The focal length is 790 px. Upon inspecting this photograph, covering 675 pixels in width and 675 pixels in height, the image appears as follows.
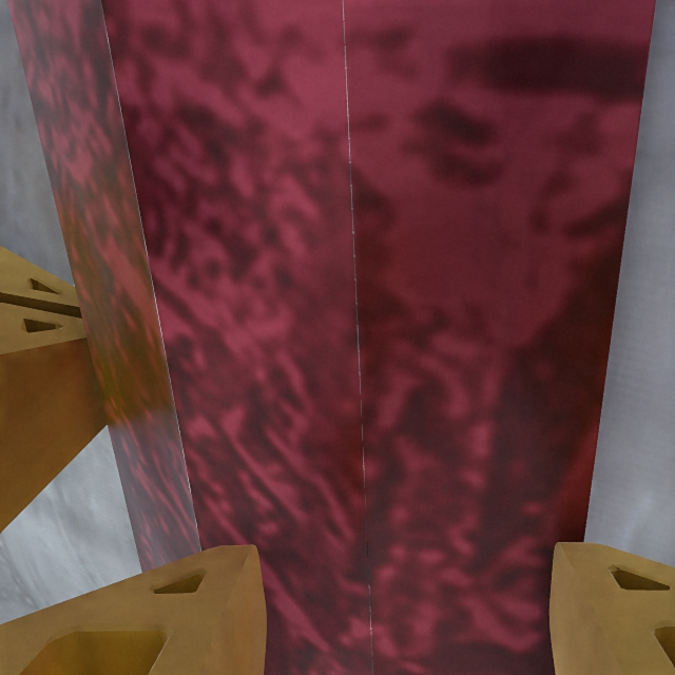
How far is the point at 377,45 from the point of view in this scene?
70 millimetres

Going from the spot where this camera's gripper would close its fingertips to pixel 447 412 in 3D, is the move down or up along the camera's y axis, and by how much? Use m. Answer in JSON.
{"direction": "up", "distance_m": 0.019}

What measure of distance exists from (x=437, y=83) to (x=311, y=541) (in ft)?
0.203

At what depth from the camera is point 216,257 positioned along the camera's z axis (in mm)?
90

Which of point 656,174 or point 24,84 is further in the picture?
point 24,84

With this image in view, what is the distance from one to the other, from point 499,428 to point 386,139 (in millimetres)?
34

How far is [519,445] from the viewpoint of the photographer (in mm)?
88

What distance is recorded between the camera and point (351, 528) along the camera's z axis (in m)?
0.100

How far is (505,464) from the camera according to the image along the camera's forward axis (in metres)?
0.090

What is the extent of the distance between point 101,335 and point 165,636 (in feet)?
0.192

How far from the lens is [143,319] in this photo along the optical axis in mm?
104

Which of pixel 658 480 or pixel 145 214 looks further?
pixel 658 480

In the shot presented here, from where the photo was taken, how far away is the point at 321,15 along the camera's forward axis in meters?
0.071

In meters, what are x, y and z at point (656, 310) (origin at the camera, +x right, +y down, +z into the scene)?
(0.044, -0.004, 0.109)

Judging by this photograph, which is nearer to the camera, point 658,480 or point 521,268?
point 521,268

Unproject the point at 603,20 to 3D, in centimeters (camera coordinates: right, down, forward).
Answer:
(2.2, -2.7, 6.6)

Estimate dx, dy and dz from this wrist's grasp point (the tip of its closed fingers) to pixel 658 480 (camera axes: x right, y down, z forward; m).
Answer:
(0.041, -0.006, 0.027)

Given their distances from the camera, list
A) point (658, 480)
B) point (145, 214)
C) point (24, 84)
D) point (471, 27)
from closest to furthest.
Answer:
point (471, 27) → point (145, 214) → point (658, 480) → point (24, 84)

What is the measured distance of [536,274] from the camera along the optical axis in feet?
0.255

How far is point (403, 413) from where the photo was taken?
0.089m

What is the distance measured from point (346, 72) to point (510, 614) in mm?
70

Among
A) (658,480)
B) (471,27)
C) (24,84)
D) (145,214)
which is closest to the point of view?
(471,27)

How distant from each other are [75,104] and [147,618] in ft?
0.199

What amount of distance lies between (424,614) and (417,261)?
0.051m

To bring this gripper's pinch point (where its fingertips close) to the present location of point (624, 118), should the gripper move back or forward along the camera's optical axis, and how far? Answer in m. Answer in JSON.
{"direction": "back", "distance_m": 0.025}

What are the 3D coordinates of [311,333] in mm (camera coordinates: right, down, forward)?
(-3, 0, 88)

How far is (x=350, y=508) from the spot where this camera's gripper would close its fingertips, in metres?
0.010
